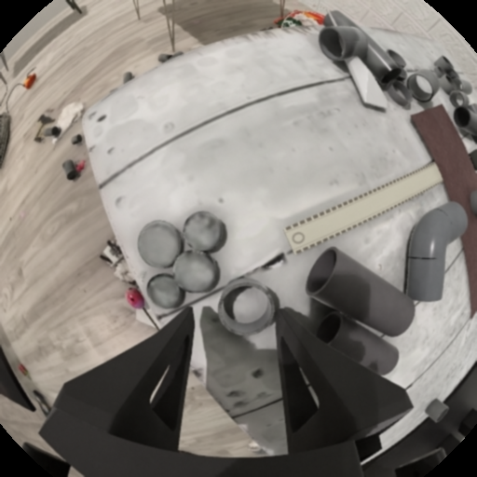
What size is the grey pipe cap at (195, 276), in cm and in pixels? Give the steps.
Real size ≈ 2.4 cm
Edge pixels: (195, 249), (195, 293)
Size in the image = 293 - 249 = 44 px
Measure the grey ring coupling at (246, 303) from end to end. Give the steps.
Real size ≈ 3.1 cm
Edge pixels: (246, 277), (246, 335)
Size in the image = 335 - 277 = 58 px
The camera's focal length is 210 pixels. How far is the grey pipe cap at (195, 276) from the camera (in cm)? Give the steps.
Depth = focal length · real size / size in the image = 210 · 2.4 / 44 = 11.5 cm
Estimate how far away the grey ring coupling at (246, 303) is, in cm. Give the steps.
Depth = focal length · real size / size in the image = 210 · 3.1 / 58 = 11.2 cm
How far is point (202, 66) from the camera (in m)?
0.120
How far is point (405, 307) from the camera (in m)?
0.088
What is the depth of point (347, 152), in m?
0.119
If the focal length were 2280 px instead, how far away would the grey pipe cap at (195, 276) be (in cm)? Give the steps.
Depth = focal length · real size / size in the image = 2280 · 2.4 / 44 = 124.4 cm
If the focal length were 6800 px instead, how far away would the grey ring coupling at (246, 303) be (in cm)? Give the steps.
Depth = focal length · real size / size in the image = 6800 · 3.1 / 58 = 363.4 cm
